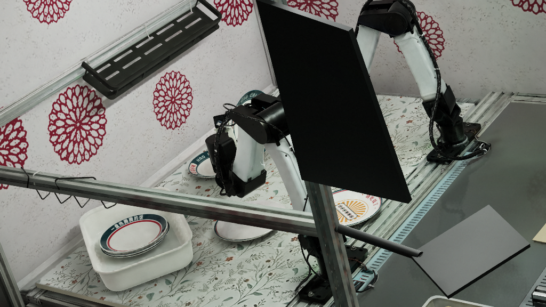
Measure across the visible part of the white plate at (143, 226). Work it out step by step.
Actual size ~ 17.9 cm
Edges: (99, 244), (167, 222)
Size in the image = sqrt((167 - 99)**2 + (244 - 222)**2) = 71 px
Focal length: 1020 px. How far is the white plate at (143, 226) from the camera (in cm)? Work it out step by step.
Depth = focal length * actual size / size in the image = 1020 * 17.9 / 71 = 257.2 cm
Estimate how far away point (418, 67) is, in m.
2.590
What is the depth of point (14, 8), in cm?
249.1
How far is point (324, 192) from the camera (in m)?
1.711
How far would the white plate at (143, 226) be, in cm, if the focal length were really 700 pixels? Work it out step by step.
Depth = focal length * actual size / size in the image = 700 * 17.9 / 71 = 176.5 cm
